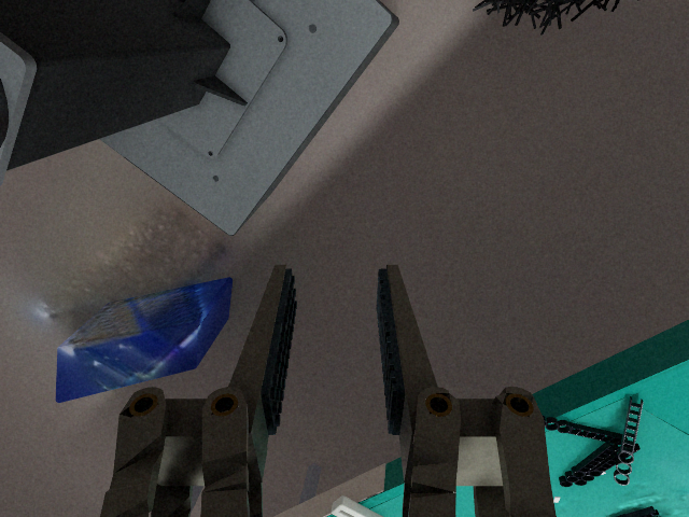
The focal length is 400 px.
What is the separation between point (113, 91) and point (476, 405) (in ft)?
1.591

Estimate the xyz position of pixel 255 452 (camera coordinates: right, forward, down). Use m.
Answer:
(-0.021, 0.096, 0.046)

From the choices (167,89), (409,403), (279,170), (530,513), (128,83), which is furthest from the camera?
(279,170)

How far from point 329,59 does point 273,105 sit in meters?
0.120

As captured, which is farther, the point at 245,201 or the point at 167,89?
the point at 245,201

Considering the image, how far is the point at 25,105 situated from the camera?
1.043ft

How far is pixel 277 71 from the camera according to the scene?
65.2 cm

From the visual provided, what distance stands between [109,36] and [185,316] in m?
0.814

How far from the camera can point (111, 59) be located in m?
0.390

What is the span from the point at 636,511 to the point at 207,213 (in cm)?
76.3

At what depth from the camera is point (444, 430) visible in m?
0.086

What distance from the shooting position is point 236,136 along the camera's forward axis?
0.716m

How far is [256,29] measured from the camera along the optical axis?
61.7 cm

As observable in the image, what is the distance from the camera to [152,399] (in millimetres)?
93

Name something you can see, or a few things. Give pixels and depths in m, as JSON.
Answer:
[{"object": "blue container", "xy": [101, 358], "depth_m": 1.176}, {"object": "black plastic strip", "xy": [640, 406], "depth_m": 0.282}]

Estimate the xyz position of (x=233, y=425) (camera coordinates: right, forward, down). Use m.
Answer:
(-0.024, 0.087, 0.036)

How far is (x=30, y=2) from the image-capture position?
356 mm

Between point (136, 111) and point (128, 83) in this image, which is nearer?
point (128, 83)
